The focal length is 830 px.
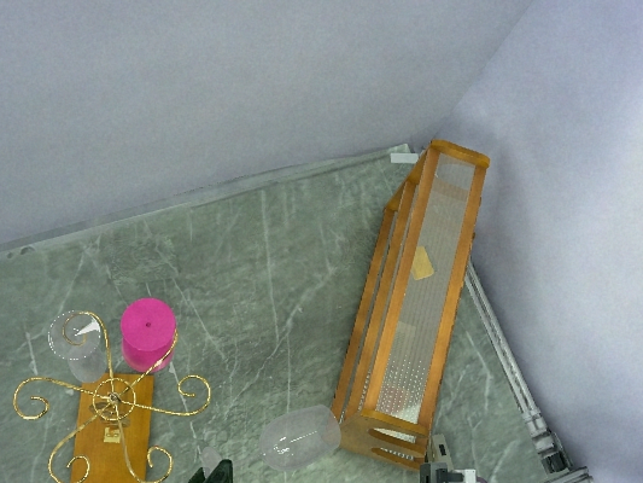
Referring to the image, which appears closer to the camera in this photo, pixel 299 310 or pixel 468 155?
pixel 468 155

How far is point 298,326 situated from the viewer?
155.2 cm

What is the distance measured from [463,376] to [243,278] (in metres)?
0.458

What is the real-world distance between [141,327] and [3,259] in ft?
1.511

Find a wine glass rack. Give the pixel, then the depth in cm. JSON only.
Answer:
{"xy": [124, 406], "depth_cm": 141.8}

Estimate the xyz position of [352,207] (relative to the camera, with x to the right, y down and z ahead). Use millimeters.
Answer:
(62, -68, 1662)

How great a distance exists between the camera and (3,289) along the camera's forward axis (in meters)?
1.458

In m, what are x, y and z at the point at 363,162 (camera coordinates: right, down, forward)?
(0.086, -0.161, 1.702)

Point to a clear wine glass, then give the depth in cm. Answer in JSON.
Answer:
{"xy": [310, 425], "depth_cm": 106.5}

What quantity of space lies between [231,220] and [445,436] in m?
0.569

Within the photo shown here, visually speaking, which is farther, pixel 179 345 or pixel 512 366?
pixel 512 366

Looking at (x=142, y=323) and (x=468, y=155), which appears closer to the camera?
(x=142, y=323)

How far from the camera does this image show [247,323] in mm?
1534

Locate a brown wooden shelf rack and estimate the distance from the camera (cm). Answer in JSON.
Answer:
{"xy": [445, 198], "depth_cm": 138.4}

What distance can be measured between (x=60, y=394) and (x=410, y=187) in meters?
0.715

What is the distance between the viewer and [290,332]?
154.5 cm

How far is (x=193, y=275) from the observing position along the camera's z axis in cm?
154.2

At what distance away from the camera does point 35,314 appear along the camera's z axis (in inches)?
57.30

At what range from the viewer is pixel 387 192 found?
1.690 m

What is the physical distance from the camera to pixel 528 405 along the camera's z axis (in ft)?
5.328
